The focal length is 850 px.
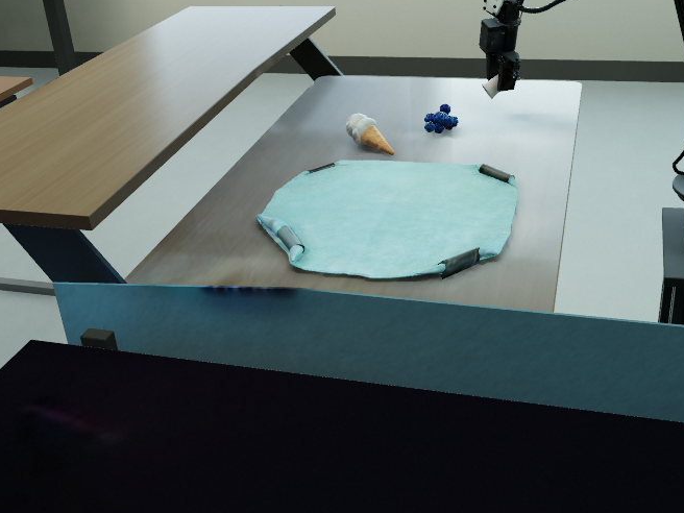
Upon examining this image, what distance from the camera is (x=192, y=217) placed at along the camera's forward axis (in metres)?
1.08

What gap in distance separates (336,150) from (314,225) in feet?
0.81

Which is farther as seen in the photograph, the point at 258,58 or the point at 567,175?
the point at 258,58

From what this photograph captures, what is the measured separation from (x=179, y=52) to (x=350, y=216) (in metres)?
0.45

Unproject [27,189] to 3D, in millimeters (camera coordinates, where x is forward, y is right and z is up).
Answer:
(869, -321, 69)

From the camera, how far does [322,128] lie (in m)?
1.33

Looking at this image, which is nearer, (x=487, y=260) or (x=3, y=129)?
(x=487, y=260)

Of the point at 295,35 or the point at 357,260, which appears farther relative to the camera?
the point at 295,35

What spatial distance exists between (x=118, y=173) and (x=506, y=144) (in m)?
0.58

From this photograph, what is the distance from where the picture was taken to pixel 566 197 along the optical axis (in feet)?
3.47

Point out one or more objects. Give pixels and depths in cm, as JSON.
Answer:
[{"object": "turquoise cloth", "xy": [474, 221], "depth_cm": 100.9}]

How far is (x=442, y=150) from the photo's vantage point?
121.8 centimetres

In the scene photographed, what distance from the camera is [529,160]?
3.829 ft

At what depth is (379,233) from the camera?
100.0 cm

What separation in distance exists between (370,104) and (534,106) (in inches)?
10.53

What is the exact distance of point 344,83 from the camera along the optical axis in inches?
59.93

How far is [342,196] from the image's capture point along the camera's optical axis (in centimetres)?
109.7

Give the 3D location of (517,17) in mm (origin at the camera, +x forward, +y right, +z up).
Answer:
(1236, 258, 351)
